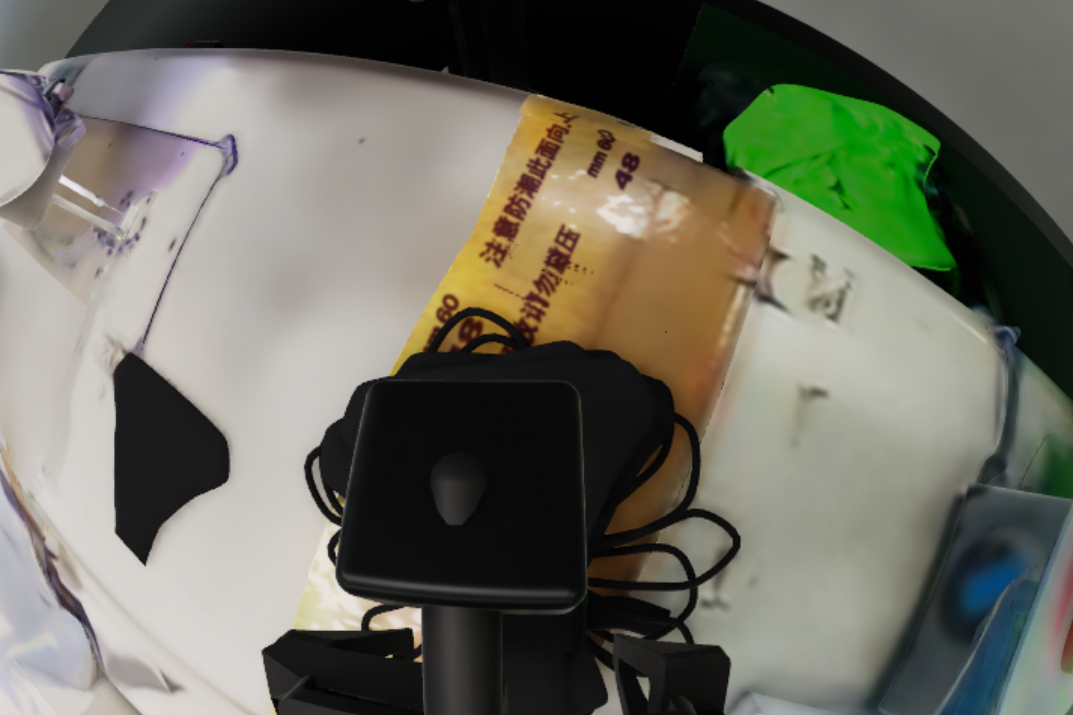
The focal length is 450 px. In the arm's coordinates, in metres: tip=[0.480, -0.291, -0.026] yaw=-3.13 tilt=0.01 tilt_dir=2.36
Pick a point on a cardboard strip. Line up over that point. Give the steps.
Cardboard strip: at (668, 282)
Going straight down, the gripper lands at: (516, 619)
Error right in the picture ≈ 0.090 m
Error up in the picture ≈ 0.184 m
Picture right, in the arm's axes = (cos(yaw), sin(yaw)) = (cos(-3.13), sin(-3.13)) = (-1.000, -0.012)
Picture up, in the arm's axes = (-sin(yaw), cos(yaw)) = (0.012, -1.000)
Move = error right * picture right + error up * picture up = 0.090 * (-1.000, -0.012) + 0.184 * (0.012, -1.000) = (-0.088, -0.185) m
Target = tip + move = (0.480, -0.291) + (-0.088, -0.185) = (0.392, -0.476) m
Length of the move = sqrt((-0.088)^2 + (-0.185)^2) = 0.205 m
Lined up before the move (within 0.02 m)? 0.205 >= 0.02, so no
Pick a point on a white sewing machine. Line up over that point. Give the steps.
White sewing machine: at (136, 228)
Going straight down, the gripper lands at: (516, 619)
Error right in the picture ≈ -0.353 m
Error up in the picture ≈ 0.258 m
Picture right, in the arm's axes = (cos(yaw), sin(yaw)) = (cos(-3.13), sin(-3.13)) = (-1.000, -0.012)
Picture up, in the arm's axes = (-sin(yaw), cos(yaw)) = (0.012, -1.000)
Move = error right * picture right + error up * picture up = -0.353 * (-1.000, -0.012) + 0.258 * (0.012, -1.000) = (0.356, -0.254) m
Target = tip + move = (0.480, -0.291) + (0.356, -0.254) = (0.836, -0.545) m
Length of the move = sqrt(0.356^2 + (-0.254)^2) = 0.437 m
Lined up before the move (within 0.02 m)? 0.437 >= 0.02, so no
